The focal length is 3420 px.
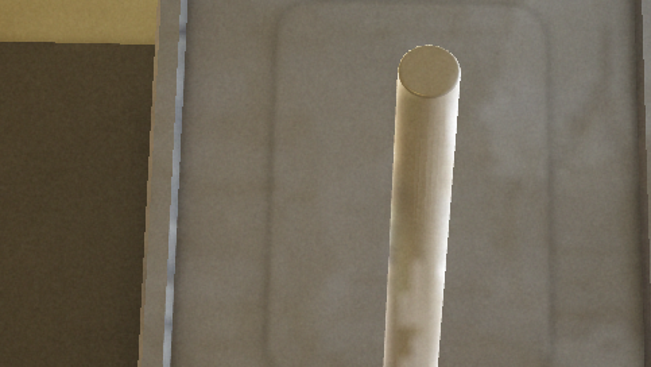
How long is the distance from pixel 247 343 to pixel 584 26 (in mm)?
375

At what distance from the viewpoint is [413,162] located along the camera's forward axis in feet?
6.435

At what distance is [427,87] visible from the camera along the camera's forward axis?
6.234ft

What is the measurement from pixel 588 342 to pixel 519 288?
0.065 m

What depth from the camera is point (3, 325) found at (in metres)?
2.676

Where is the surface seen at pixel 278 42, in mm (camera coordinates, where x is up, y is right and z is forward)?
(107, -36, 2607)

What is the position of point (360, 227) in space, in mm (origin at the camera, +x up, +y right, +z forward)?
(-32, 26, 2525)

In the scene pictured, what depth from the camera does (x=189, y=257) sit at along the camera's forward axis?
8.250 ft

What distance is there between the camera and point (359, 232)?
2523 mm

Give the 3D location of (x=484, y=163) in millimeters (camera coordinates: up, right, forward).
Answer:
(15, 119, 2553)

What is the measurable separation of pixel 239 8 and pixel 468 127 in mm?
204

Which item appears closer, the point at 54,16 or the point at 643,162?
the point at 643,162

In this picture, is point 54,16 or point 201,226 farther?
point 54,16

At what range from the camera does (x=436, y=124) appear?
192.4cm

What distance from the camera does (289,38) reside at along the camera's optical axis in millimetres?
2608

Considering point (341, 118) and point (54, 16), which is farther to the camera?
point (54, 16)

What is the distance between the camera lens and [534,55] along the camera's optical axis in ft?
8.537

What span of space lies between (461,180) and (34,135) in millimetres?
403

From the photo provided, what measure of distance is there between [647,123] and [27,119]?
52.5 cm

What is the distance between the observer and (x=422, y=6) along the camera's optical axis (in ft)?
8.609

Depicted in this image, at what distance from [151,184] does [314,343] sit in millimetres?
178
